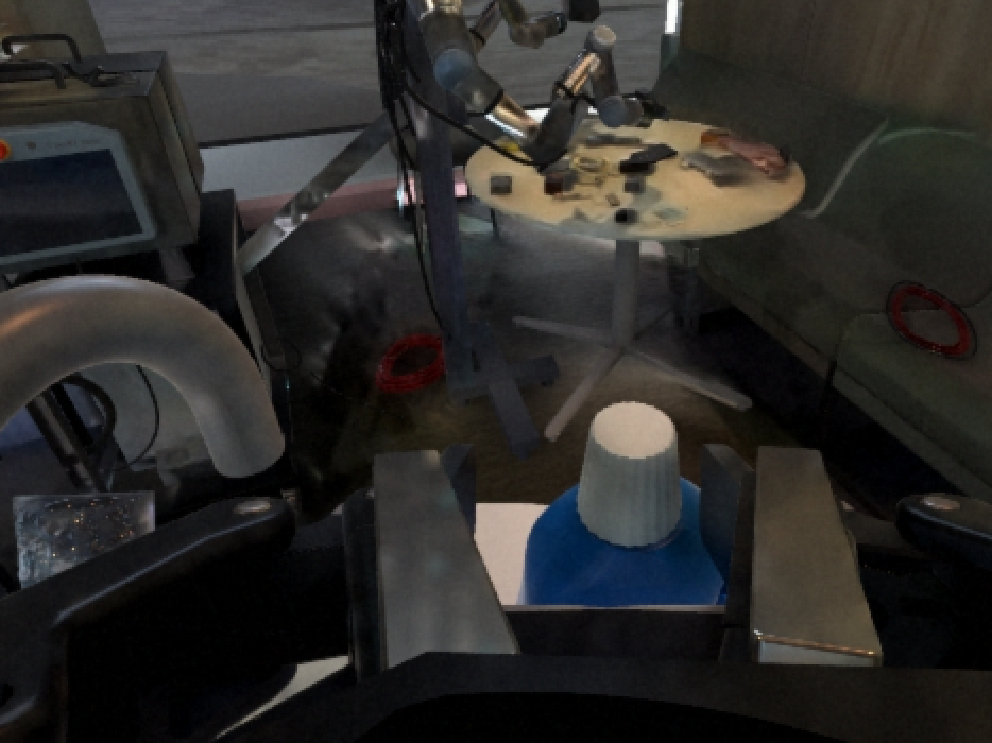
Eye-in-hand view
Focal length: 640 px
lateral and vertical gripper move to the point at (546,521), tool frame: 0.4in to the left and 0.5in down
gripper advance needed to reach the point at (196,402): 0.8in
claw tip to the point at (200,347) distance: 3.9in
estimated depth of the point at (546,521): 6.3in
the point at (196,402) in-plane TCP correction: 4.0in to the left and 0.6in up
